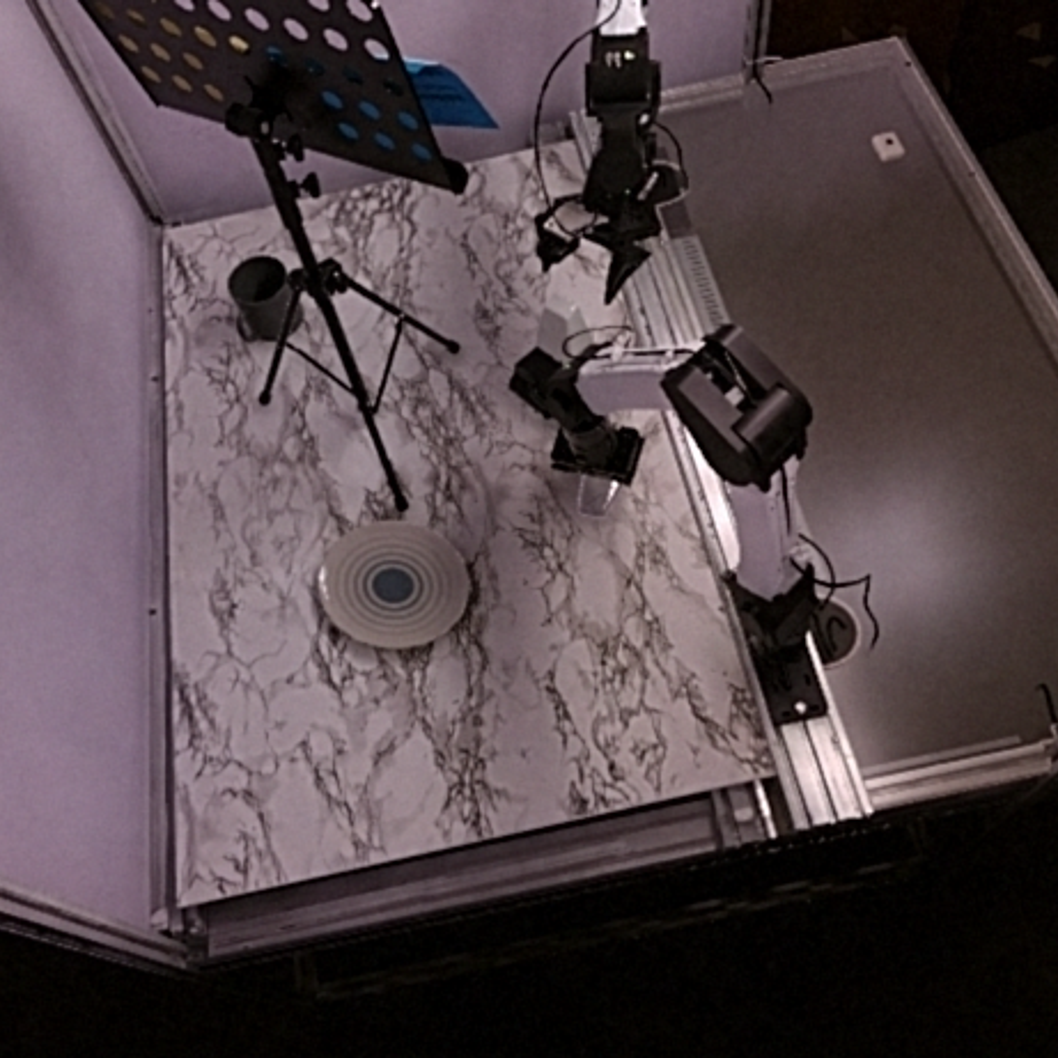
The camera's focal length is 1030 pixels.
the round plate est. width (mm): 201
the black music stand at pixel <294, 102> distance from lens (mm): 1037
